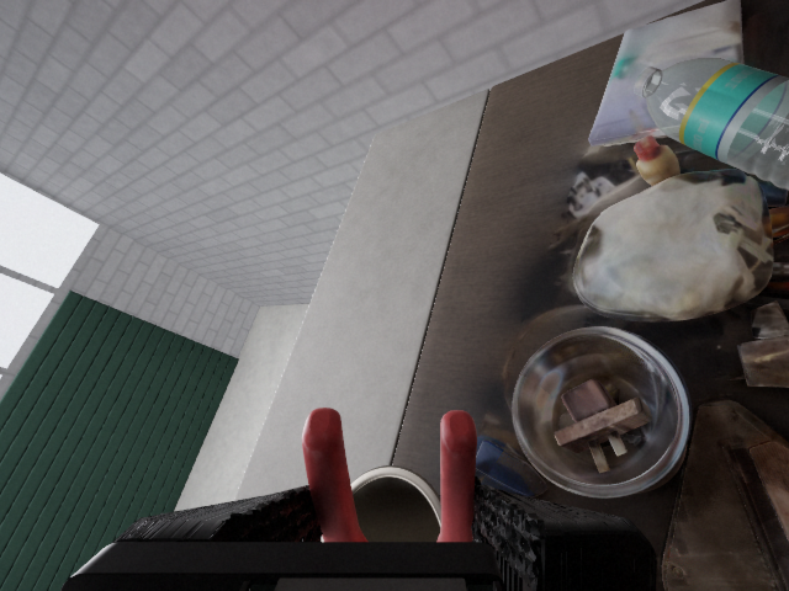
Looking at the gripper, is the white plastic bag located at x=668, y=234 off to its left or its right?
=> right
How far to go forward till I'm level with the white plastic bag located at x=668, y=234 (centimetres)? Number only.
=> 23.8
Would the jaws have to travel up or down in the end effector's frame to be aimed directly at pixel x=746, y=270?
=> up
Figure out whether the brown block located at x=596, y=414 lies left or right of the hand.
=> right
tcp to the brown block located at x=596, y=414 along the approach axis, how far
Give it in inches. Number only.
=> 8.0
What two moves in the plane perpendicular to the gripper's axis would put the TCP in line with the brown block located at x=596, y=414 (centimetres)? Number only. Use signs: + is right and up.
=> 15.8, -3.4
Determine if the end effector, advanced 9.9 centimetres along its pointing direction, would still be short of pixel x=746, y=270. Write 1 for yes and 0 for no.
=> 1
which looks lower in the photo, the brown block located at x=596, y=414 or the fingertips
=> the fingertips
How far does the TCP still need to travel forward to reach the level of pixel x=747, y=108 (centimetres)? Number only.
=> 23.6
